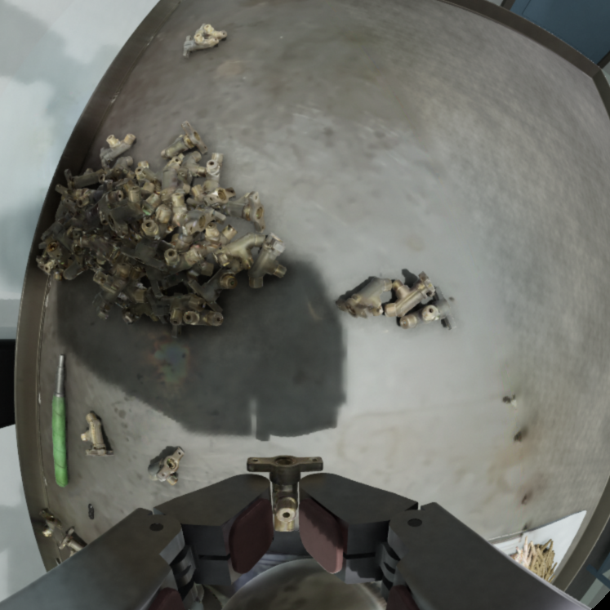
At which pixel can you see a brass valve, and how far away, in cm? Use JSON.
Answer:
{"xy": [407, 299], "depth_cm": 21.5}

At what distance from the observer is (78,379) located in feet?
0.758

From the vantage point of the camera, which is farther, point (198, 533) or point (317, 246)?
point (317, 246)

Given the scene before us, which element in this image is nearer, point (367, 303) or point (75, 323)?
point (367, 303)

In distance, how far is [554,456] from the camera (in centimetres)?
22.1

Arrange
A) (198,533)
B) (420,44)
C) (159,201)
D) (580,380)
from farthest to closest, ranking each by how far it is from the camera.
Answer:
(420,44)
(580,380)
(159,201)
(198,533)

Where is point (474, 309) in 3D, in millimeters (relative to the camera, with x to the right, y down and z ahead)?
(148, 4, 232)

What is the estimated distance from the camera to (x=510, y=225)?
0.237m

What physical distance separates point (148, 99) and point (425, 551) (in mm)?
416

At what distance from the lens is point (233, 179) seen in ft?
0.791

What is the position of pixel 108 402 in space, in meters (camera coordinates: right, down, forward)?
(-0.184, 0.094, 0.230)

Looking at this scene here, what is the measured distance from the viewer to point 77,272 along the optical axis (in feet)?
0.720

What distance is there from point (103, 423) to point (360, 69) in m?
0.450

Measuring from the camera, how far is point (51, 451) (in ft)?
0.740

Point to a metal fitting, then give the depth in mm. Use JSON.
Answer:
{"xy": [288, 489], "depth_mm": 124}

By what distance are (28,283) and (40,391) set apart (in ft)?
0.397

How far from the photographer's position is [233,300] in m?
0.234

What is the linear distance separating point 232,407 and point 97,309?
13.1 cm

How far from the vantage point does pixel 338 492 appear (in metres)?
0.108
